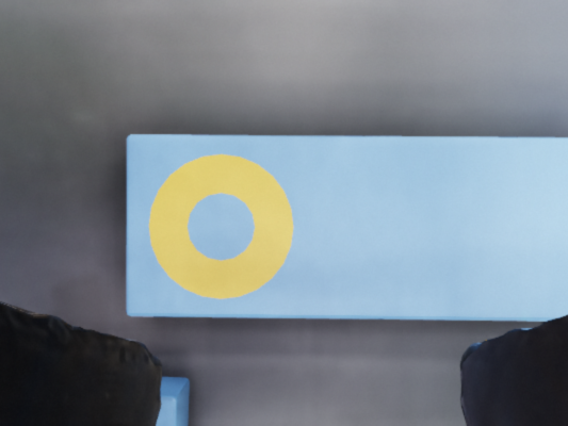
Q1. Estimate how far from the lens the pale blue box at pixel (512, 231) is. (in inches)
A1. 4 in.

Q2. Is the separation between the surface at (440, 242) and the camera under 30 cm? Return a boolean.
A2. True

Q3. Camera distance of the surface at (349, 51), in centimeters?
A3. 13 cm.

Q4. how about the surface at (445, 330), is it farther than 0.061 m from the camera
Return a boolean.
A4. True

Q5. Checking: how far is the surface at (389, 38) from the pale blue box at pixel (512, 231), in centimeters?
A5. 6 cm.

